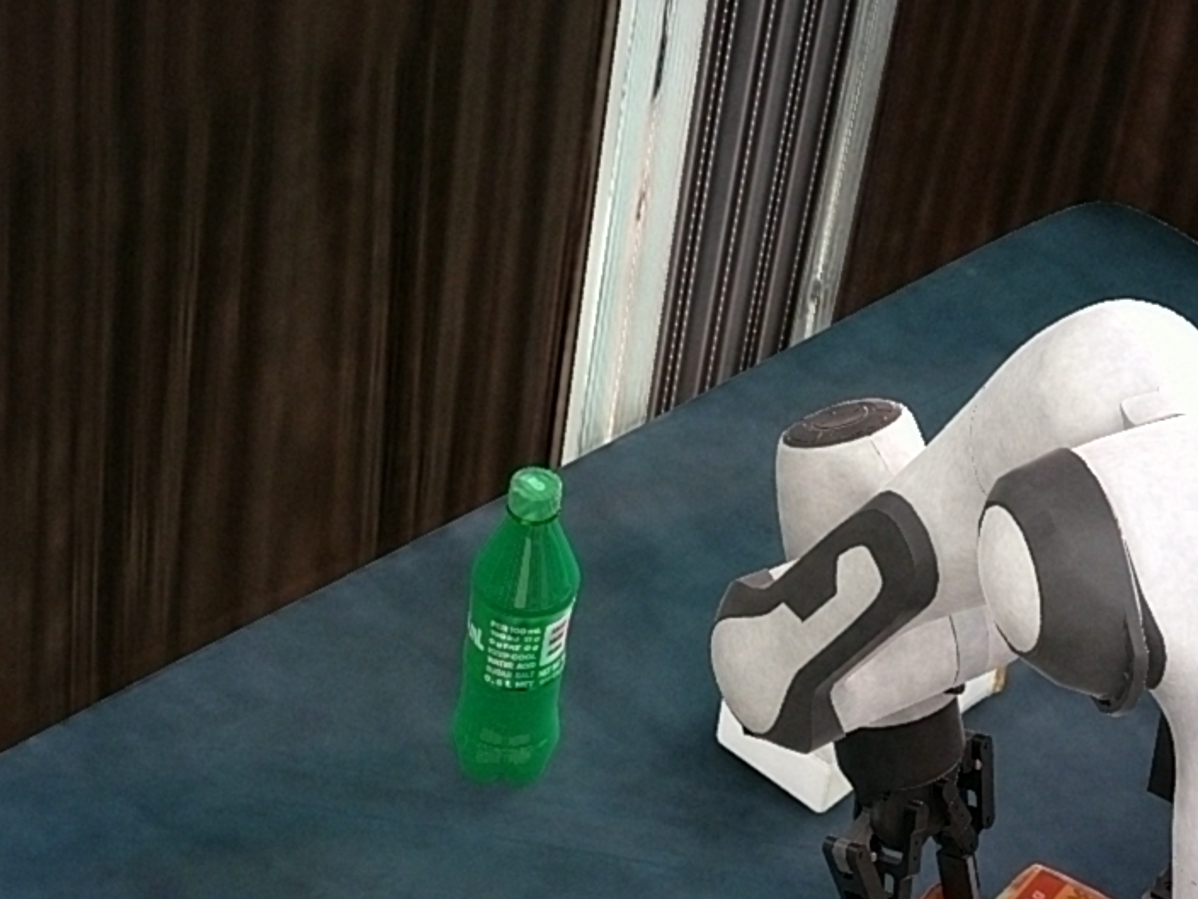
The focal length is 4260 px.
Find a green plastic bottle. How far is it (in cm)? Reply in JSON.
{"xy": [516, 574], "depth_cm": 253.2}
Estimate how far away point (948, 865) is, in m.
2.52
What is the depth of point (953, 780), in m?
2.48
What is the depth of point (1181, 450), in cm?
189.0
